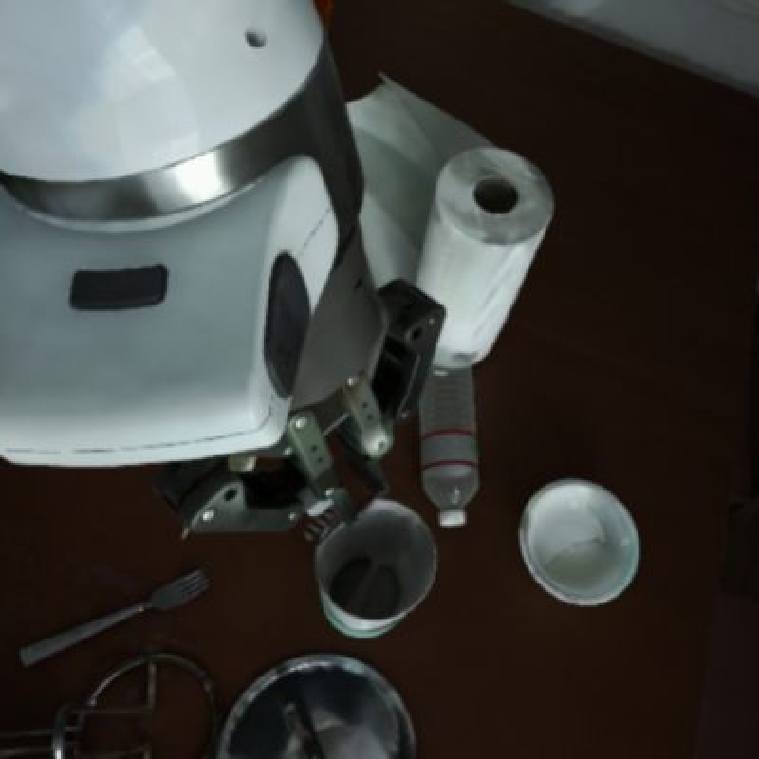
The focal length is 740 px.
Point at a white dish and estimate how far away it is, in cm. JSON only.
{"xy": [575, 532], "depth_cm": 84.7}
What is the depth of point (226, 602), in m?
0.777
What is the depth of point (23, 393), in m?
0.155
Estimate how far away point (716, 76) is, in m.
1.270
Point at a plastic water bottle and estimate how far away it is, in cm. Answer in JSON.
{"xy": [450, 410], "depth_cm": 83.8}
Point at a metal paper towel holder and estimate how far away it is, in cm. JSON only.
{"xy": [59, 733], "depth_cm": 46.9}
